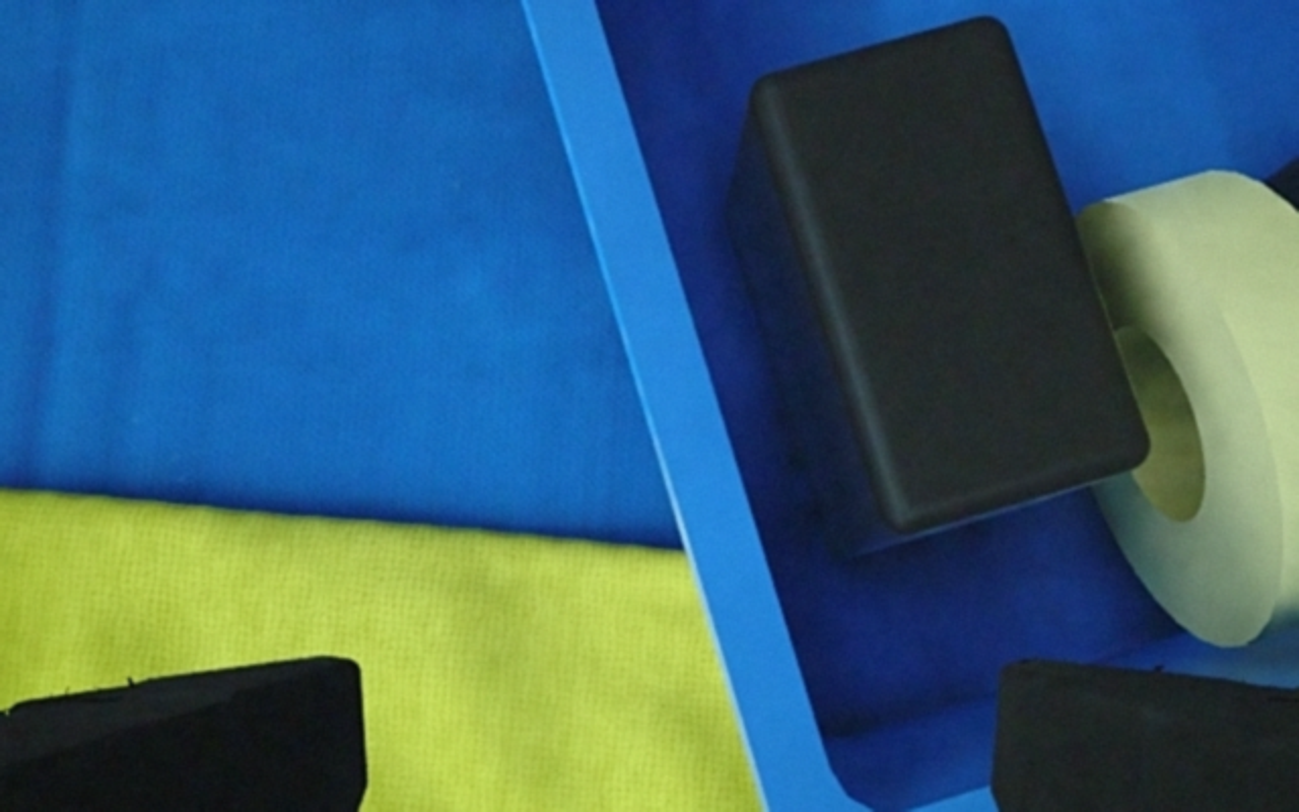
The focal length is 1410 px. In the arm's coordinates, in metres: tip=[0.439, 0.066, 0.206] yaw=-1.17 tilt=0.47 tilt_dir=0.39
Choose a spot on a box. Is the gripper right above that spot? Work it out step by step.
Box: at (918, 384)
Going straight down, the gripper lands at: (650, 668)
Gap right in the picture ≈ 0.036 m
Gap up in the picture ≈ 0.040 m
Picture right, in the arm's axes = (cos(yaw), sin(yaw)) = (cos(-1.17), sin(-1.17)) = (0.390, -0.921)
Picture up, in the arm's axes = (-sin(yaw), cos(yaw)) = (0.921, 0.390)
Move = gap right × picture right + gap up × picture up = 0.036 × (0.390, -0.921) + 0.040 × (0.921, 0.390) = (0.051, -0.018) m
New position = tip + move = (0.439, 0.066) + (0.051, -0.018) = (0.490, 0.048) m
Distance to move = √(0.051² + (-0.018)²) = 0.054 m
Lined up (within 0.02 m)? 0.054 ≥ 0.02, so no
